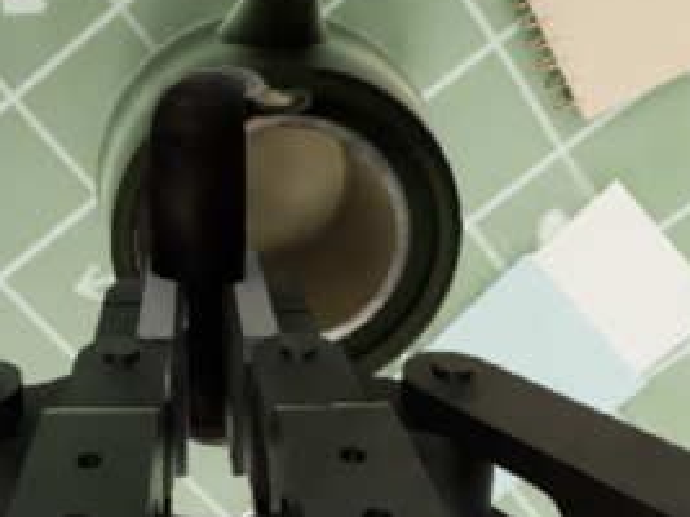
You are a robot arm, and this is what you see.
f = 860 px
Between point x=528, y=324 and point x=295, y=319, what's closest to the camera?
Going with point x=295, y=319.
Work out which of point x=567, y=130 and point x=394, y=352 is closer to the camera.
Point x=394, y=352 is closer.
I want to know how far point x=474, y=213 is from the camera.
Somewhere near 32.9 cm.
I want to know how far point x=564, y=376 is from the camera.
Somewhere near 35.6 cm.
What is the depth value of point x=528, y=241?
It's about 33.7 cm away.
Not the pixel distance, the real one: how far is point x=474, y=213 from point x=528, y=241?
I'd say 2.4 cm.
